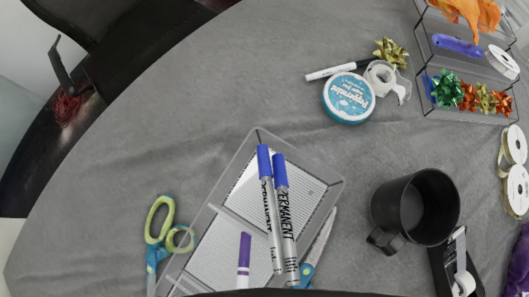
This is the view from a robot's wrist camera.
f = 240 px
> Ignore everything else; how wide is the round teal tin near (347, 94)?
0.076 meters
> Need depth of the red bow near (505, 100) from the camera.
0.301 meters
> Which is closer: the silver marker near (276, 233), the small tape roll near (377, 68)?
the silver marker
> What's the distance from my viewpoint to the round teal tin near (347, 94)?
0.319 meters
